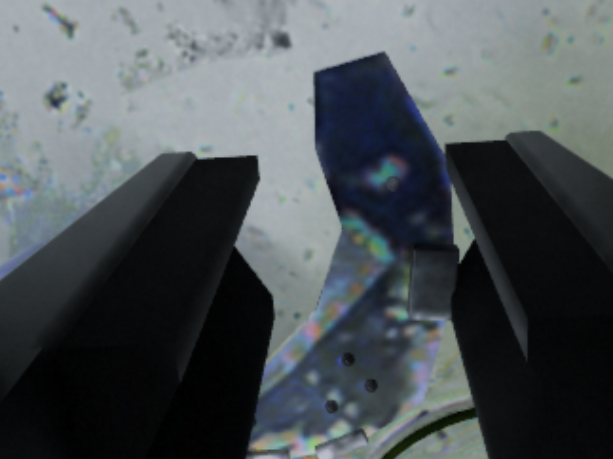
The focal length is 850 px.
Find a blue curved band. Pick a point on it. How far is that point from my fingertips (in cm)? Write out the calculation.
Where the fingertips would meet: pixel (356, 237), depth ≈ 10.6 cm
Blue curved band: pixel (403, 175), depth ≈ 10.3 cm
Ahead = object depth − fingertip depth = 10.3 − 10.6 = -0.3 cm
Right of the fingertips ≈ 0.6 cm
Down from the fingertips ≈ -0.7 cm
Straight-line distance = √(ahead² + right² + down²) = √((-0.3)² + 0.6² + (-0.7)²) = 1.0 cm
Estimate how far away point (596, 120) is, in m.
0.20
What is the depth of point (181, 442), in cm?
6.8
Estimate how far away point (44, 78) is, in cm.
19.6
